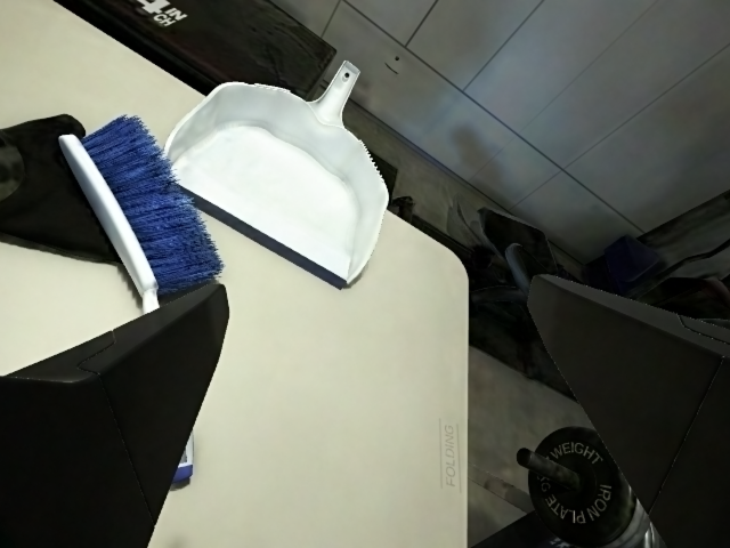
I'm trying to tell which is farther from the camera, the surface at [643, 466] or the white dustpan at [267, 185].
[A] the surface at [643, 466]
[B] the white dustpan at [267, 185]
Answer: B
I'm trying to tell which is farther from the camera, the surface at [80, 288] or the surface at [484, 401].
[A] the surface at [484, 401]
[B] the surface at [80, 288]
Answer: A
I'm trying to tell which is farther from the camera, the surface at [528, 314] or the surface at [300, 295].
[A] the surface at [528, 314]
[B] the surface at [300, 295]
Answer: A
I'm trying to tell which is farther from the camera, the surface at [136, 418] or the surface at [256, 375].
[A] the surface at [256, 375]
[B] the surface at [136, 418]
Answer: A
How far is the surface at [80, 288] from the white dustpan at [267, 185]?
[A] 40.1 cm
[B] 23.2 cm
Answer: B
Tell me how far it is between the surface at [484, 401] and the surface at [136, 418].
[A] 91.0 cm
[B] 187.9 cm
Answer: B
